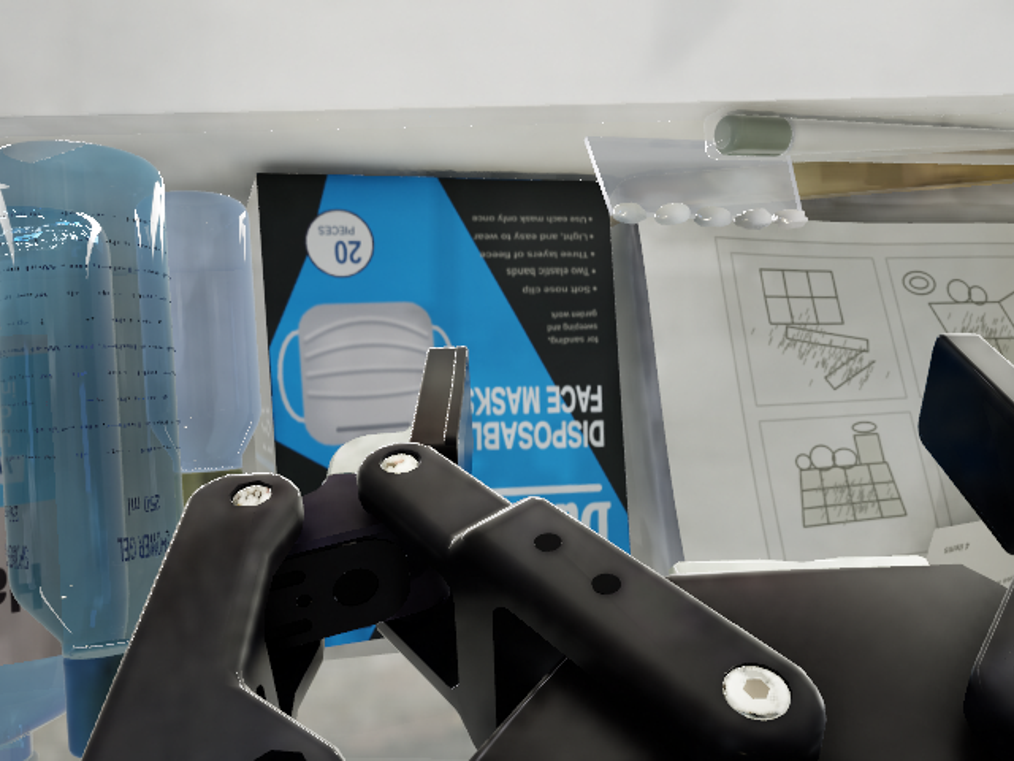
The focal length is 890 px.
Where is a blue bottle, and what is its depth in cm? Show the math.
Location: (54, 411)
Edges: (73, 141), (101, 657)
Size in the image = √((101 - 73)² + (657 - 141)²) = 517 px
Physical size ≈ 14.9 cm
Distance from the camera = focal length · physical size / size in the image = 890 · 14.9 / 517 = 25.6 cm
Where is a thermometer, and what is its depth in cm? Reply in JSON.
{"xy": [729, 137], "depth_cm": 26.1}
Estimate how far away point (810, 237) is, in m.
0.338
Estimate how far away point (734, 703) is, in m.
0.075
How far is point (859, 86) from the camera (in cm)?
26.3
